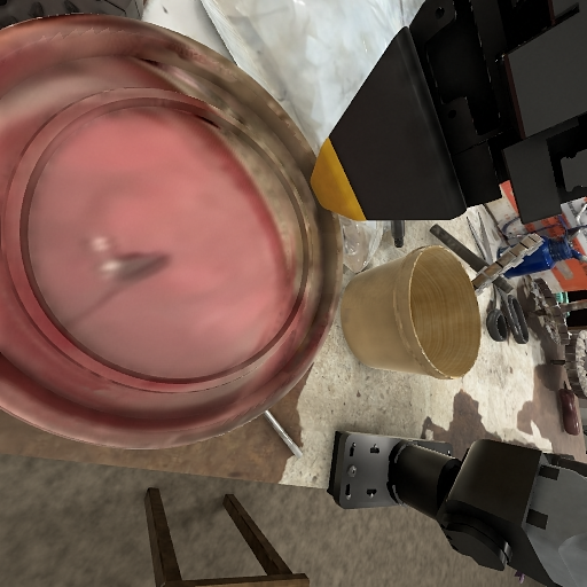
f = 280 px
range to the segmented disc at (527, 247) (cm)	36.8
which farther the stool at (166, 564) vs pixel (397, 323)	stool at (166, 564)
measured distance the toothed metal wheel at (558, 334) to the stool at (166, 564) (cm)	96.0
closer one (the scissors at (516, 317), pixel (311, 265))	pixel (311, 265)
